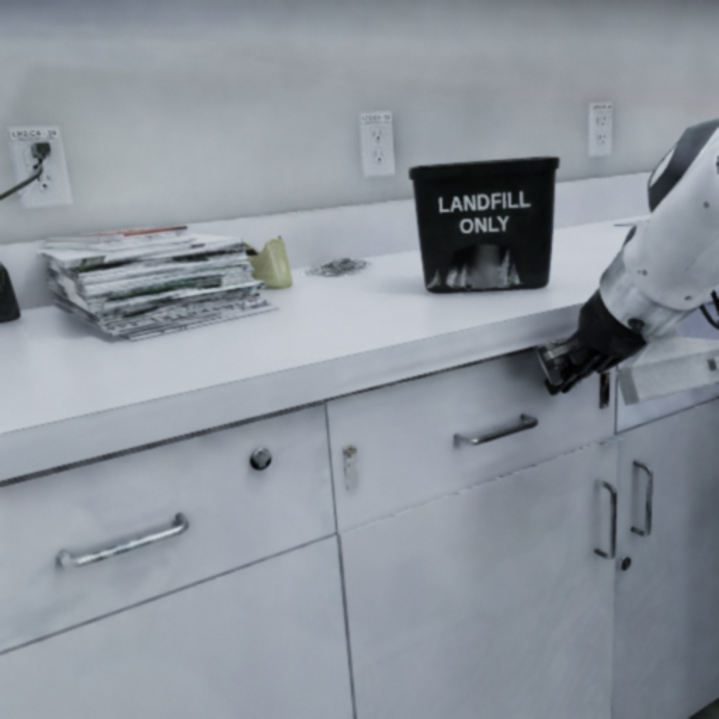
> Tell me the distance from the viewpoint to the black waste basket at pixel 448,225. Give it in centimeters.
93.0 centimetres
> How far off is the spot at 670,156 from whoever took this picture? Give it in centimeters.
66.5 centimetres
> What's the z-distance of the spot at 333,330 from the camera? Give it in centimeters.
80.7 centimetres
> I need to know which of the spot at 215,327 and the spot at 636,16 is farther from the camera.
the spot at 636,16
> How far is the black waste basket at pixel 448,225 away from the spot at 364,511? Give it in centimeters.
38.2 centimetres
